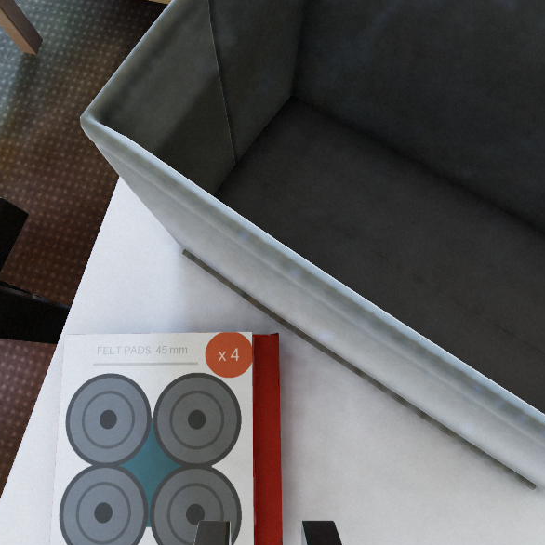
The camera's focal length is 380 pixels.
Operator: What depth does the camera see pixel 414,307 at?
A. 16.7 cm B. 54.0 cm C. 24.7 cm D. 36.5 cm
Robot: C
Operator: Pixel 189,418 from pixel 152,55, distance?
A. 27.1 cm B. 16.7 cm
Robot: B
Operator: What is the distance between the camera and pixel 27,504?
A. 22.4 cm B. 11.4 cm
Robot: A
Operator: Which is farther out, pixel 30,128 or pixel 152,55?
A. pixel 30,128 B. pixel 152,55
Robot: A
Operator: Pixel 48,33: how much farther than pixel 189,418?
A. 74.1 cm B. 108.7 cm
Robot: B
Operator: Tell me how far into the scene pixel 152,74 sits, measured from the camera.
A. 3.8 cm B. 15.3 cm C. 7.6 cm
Robot: B
Operator: Give me the direct distance from pixel 152,74 to pixel 27,504.
A. 41.3 cm B. 25.8 cm C. 66.1 cm
Robot: B
